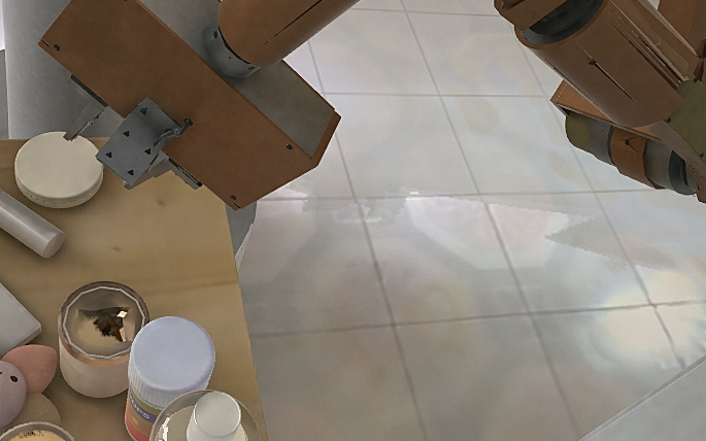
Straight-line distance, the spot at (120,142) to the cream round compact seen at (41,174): 24 centimetres.
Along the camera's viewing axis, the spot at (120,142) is 44 centimetres out.
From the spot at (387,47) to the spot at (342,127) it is 32 centimetres.
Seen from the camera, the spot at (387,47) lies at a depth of 200 centimetres.
